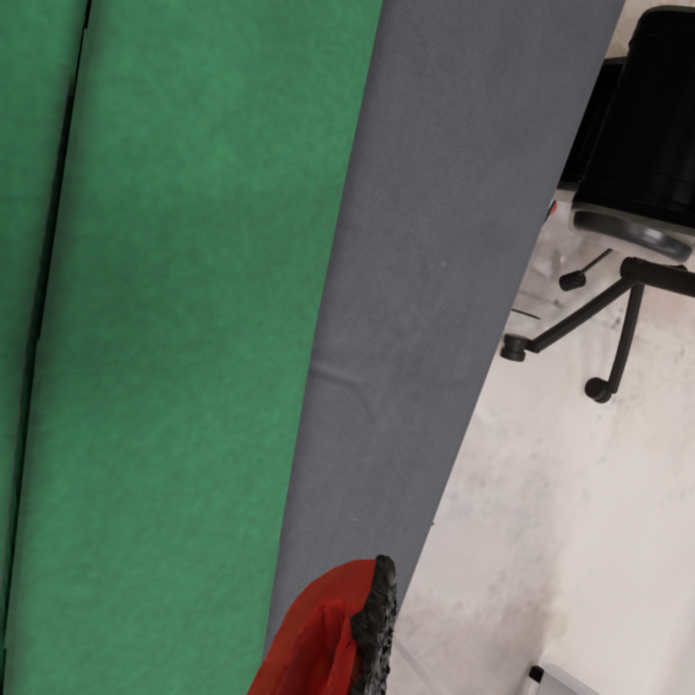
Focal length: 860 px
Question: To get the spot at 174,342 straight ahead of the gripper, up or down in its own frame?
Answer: down

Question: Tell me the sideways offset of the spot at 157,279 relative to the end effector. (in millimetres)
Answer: 93 millimetres left

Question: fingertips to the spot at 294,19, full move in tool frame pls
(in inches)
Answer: 2.3 inches left, 2.6 inches up, 6.6 inches forward

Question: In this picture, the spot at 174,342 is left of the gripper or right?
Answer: left

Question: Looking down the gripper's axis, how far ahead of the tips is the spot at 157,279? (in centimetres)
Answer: 13.3 centimetres

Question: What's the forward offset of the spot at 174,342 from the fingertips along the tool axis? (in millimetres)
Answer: 135 millimetres

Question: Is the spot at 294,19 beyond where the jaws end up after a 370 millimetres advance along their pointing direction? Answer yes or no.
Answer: no

